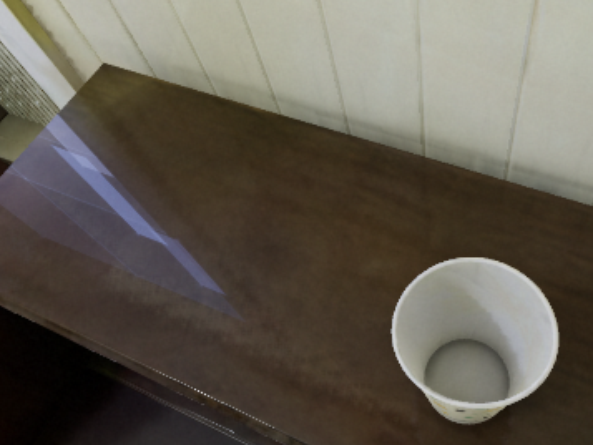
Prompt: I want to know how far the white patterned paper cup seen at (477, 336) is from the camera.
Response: About 37.5 cm

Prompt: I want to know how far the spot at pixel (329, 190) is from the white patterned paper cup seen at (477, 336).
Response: About 18.9 cm

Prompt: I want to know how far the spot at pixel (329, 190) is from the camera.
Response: About 49.1 cm

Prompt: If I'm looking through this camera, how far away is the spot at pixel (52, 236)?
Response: About 53.5 cm

